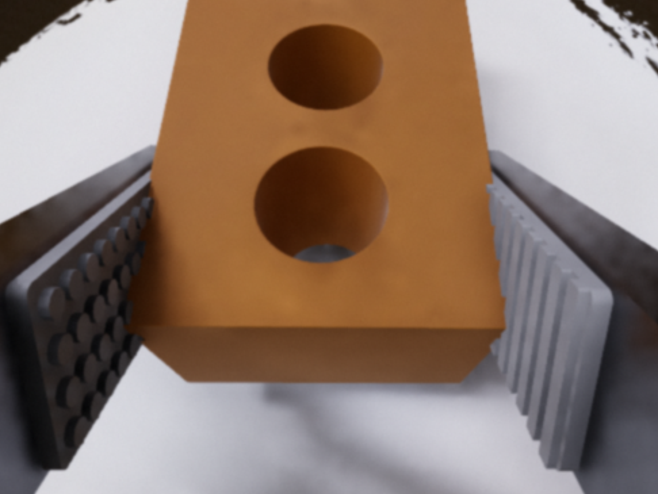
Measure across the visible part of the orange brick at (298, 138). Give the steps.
Actual size ≈ 5.2 cm
Endpoints: (158, 138), (486, 138)
Size in pixels = 486 − 158 = 328 px
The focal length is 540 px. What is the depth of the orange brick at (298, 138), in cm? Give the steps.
Distance = focal length × actual size / size in pixels = 540 × 5.2 / 328 = 8.6 cm
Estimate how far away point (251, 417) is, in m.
0.12
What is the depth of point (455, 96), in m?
0.09
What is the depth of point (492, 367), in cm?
12.5
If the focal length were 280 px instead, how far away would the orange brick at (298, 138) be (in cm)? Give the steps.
Distance = focal length × actual size / size in pixels = 280 × 5.2 / 328 = 4.4 cm
